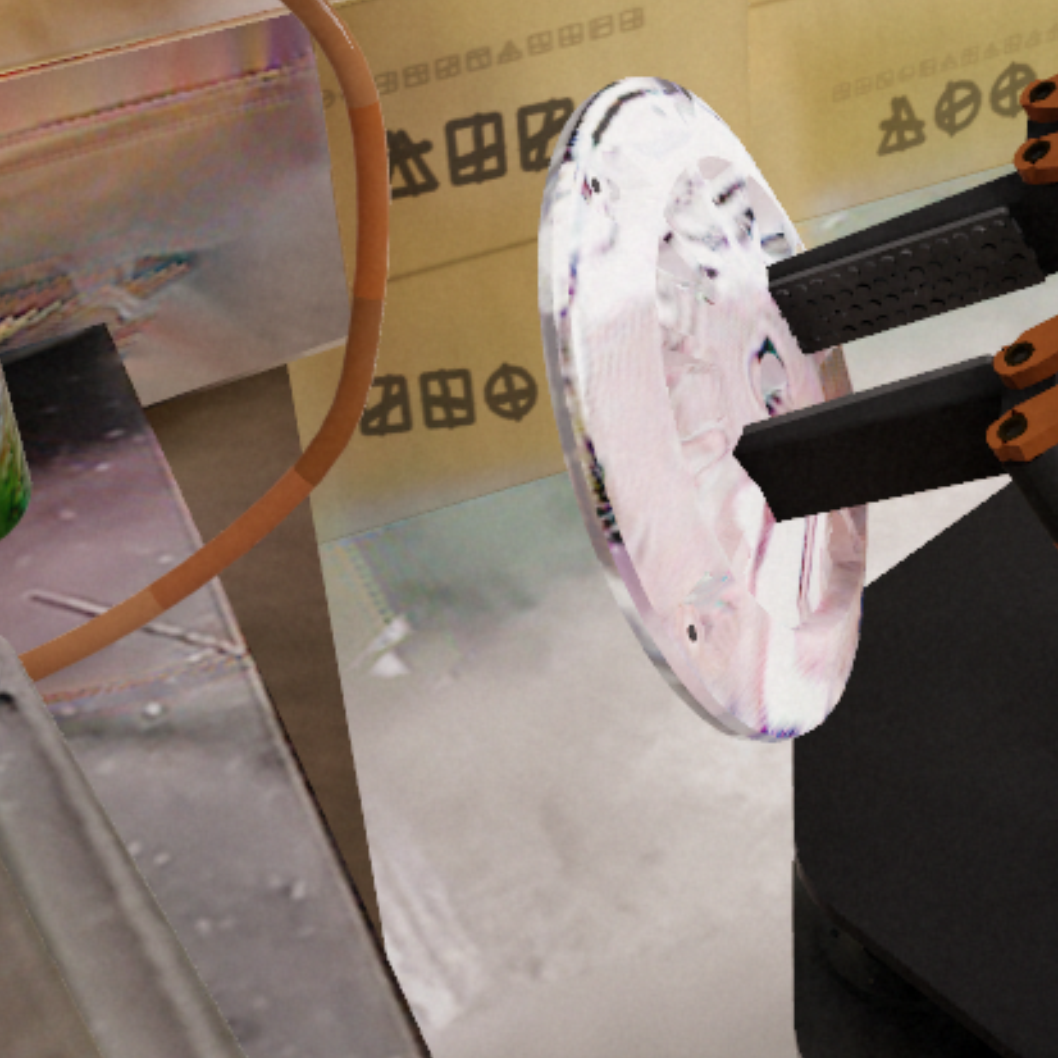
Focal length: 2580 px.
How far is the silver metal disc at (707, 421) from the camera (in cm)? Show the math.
True size: about 13.7 cm
Endpoints: (622, 79), (787, 740)
Size in the image = sqrt((787 - 622)^2 + (740 - 79)^2) = 681 px
Distance = focal length * true size / size in the image = 2580 * 13.7 / 681 = 51.9 cm
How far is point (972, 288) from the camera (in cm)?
52.8
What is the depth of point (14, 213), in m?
1.027
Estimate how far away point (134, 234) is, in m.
1.058
